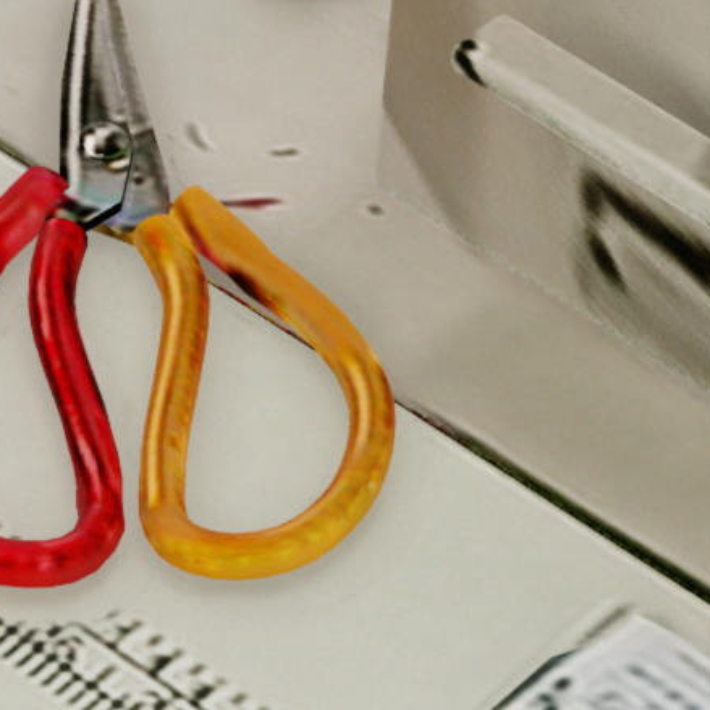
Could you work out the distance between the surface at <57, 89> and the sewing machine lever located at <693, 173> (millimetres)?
174

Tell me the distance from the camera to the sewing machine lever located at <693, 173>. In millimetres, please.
941

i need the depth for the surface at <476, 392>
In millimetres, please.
1013

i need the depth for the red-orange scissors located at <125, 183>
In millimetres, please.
1038

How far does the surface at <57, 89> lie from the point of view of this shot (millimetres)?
1068

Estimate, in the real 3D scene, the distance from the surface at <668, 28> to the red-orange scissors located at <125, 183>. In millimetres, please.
126

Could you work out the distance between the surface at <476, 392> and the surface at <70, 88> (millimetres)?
107

